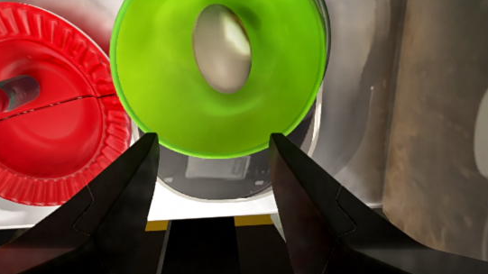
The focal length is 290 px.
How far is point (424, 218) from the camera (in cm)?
22.1
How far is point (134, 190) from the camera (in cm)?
8.4
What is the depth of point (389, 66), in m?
0.25
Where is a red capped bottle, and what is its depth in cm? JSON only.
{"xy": [26, 87], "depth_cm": 23.4}
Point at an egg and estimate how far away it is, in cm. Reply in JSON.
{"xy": [219, 70], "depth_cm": 17.3}
